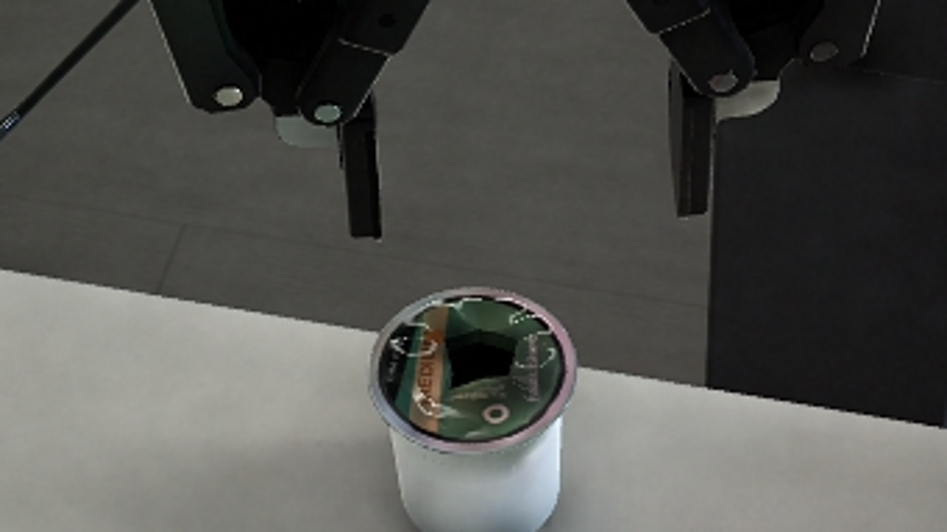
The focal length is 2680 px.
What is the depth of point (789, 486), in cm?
62.0
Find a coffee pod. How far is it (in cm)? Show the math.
Pixel: (447, 394)
Endpoints: (385, 419), (559, 419)
Span in the image = 559 - 385 = 174 px
Real span ~ 3.8 cm
Depth = focal length * real span / span in the image = 2680 * 3.8 / 174 = 58.5 cm
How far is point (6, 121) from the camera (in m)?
1.728
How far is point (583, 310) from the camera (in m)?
1.750
